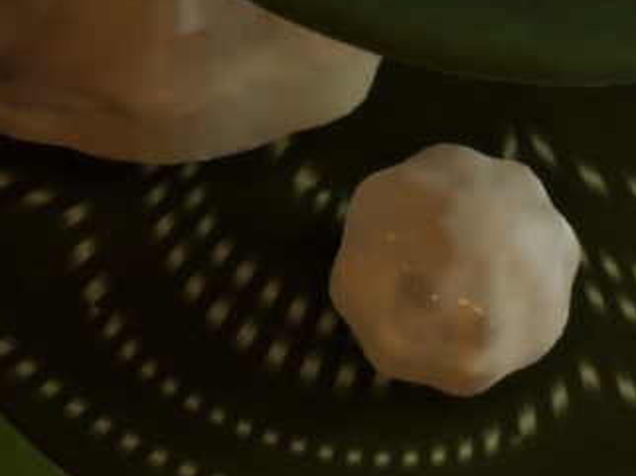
<question>Teleop here, how wide is the cream lobed ball so I can set the jaws in meters?</question>
<answer>To fit around the cream lobed ball, the fingers should spread 0.045 m.</answer>
<question>Depth reading at the cream lobed ball in meters?</question>
<answer>In this image, the depth of the cream lobed ball is roughly 0.273 m.</answer>
